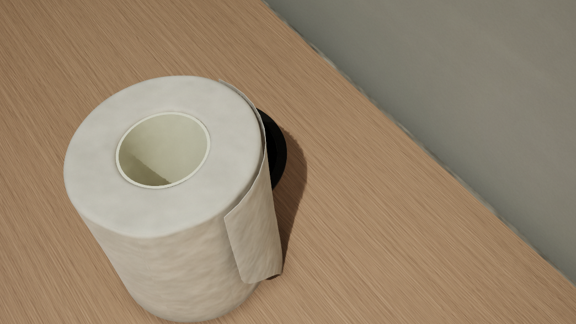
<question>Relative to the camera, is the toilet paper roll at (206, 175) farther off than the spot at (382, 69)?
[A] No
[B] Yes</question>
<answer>[A] No</answer>
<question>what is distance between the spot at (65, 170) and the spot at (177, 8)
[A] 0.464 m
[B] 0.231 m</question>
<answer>[B] 0.231 m</answer>
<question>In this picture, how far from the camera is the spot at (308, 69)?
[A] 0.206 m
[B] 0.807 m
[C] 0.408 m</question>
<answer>[C] 0.408 m</answer>
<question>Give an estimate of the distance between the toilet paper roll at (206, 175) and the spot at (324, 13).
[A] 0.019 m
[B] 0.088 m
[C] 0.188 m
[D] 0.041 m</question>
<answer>[C] 0.188 m</answer>
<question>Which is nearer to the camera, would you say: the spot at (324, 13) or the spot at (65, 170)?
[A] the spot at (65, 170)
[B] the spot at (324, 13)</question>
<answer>[A] the spot at (65, 170)</answer>
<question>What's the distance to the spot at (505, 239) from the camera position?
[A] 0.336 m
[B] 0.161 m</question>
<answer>[A] 0.336 m</answer>
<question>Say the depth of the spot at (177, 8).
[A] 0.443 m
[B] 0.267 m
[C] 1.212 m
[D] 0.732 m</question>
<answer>[A] 0.443 m</answer>
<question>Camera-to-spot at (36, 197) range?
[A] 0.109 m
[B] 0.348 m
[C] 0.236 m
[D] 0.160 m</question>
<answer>[B] 0.348 m</answer>
